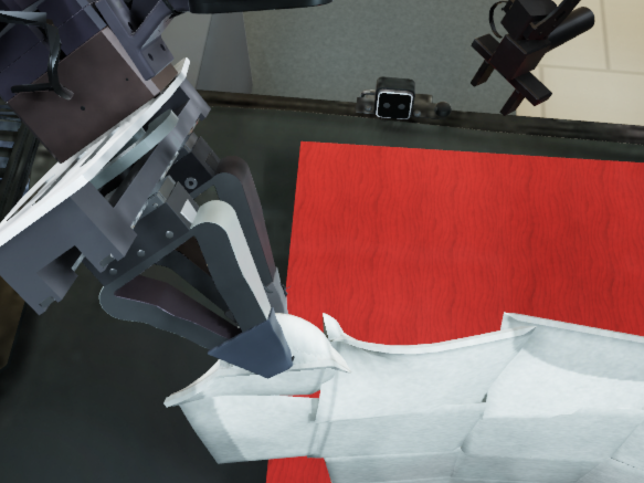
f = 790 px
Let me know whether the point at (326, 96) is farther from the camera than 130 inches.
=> no
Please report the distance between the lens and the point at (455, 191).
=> 32.8 inches
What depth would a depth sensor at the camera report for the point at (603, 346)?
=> 13.8 inches
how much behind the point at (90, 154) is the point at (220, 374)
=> 2.8 inches
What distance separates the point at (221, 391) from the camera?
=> 14.0 inches
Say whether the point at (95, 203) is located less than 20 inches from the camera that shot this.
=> yes
